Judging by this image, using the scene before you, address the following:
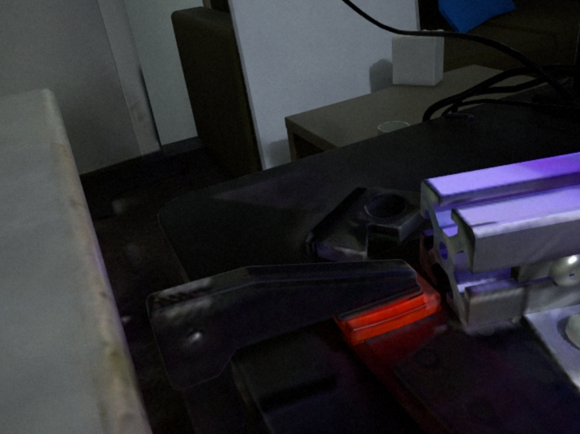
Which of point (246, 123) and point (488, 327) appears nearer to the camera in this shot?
point (488, 327)

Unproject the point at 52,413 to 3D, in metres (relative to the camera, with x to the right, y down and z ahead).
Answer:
(-0.073, 0.061, 0.162)

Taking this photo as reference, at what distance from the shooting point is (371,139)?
382 millimetres

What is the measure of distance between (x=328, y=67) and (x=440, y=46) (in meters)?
0.334

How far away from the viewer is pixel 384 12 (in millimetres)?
1582

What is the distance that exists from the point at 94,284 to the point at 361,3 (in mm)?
1505

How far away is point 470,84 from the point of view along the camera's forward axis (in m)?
1.374

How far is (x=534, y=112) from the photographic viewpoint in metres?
0.389

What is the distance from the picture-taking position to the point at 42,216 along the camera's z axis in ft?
0.943

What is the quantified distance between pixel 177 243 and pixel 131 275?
1398 millimetres

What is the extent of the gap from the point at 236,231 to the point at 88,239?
7.6 cm

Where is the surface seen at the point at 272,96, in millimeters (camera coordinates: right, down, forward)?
(-52, -347, 1510)

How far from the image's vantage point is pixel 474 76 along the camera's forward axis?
143.4 centimetres

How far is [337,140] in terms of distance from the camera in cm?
114.6

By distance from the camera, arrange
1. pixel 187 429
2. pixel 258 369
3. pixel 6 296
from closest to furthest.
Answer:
1. pixel 258 369
2. pixel 6 296
3. pixel 187 429

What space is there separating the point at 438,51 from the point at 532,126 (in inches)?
42.93

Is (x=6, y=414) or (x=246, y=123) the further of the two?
(x=246, y=123)

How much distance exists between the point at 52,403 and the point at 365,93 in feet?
5.133

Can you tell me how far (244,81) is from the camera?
149.2 cm

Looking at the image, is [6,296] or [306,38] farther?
[306,38]

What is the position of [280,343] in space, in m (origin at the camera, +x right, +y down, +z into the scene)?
(-0.004, 0.050, 0.207)

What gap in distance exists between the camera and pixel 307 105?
5.130ft

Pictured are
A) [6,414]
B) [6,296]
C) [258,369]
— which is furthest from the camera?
[6,296]
